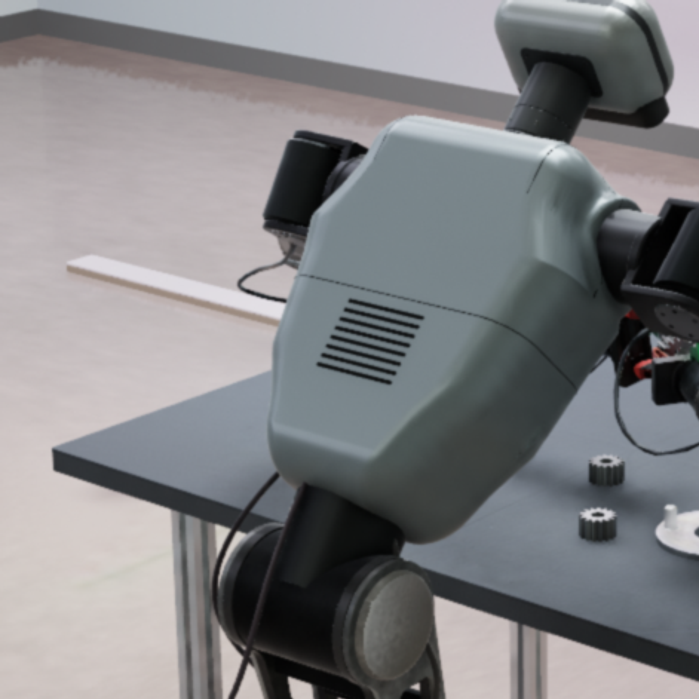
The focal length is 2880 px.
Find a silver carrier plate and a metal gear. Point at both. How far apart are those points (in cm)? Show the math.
Silver carrier plate: at (675, 540), depth ≈ 321.2 cm
Metal gear: at (598, 526), depth ≈ 322.7 cm
Offset across the image ≈ 8.7 cm
Depth offset = 322.7 - 321.2 = 1.5 cm
Distance = sqrt(offset across the image^2 + depth offset^2) = sqrt(8.7^2 + 1.5^2) = 8.8 cm
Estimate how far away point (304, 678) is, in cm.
278.1
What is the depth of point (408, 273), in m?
2.740
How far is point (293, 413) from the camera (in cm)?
272.8
